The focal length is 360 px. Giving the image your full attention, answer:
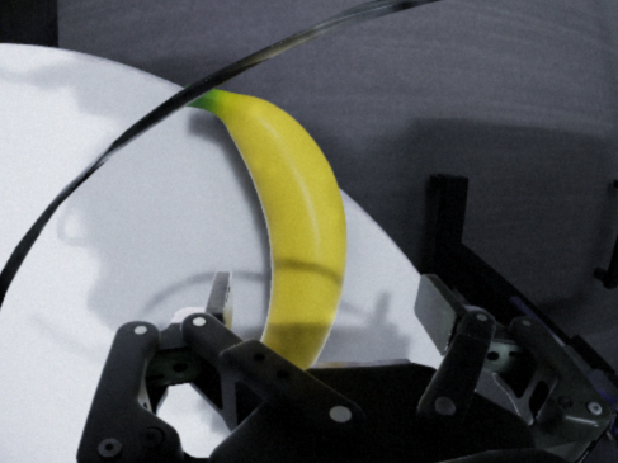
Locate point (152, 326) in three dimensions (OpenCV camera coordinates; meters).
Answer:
(-0.048, 0.030, 0.103)

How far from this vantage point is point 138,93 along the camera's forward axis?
0.505 feet

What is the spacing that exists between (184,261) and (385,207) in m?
0.857

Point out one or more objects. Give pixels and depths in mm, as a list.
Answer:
- yellow banana [293,221]: 150 mm

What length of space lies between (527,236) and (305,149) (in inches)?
47.52

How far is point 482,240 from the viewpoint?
1.072 meters

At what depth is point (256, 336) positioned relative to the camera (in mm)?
208

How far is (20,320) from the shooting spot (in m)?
0.184

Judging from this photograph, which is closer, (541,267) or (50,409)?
(50,409)

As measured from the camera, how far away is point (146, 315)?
19.4cm

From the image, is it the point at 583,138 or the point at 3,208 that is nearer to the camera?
the point at 3,208

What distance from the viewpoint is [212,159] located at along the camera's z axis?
0.170 metres

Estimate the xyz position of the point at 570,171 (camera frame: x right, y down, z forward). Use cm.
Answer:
(91.2, -21.5, 103.6)

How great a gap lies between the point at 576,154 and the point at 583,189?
0.140 metres

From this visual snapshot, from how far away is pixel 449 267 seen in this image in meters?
0.869

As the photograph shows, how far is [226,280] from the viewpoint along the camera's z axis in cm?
14.2

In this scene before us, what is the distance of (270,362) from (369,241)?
120 mm

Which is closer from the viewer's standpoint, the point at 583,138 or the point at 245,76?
the point at 245,76
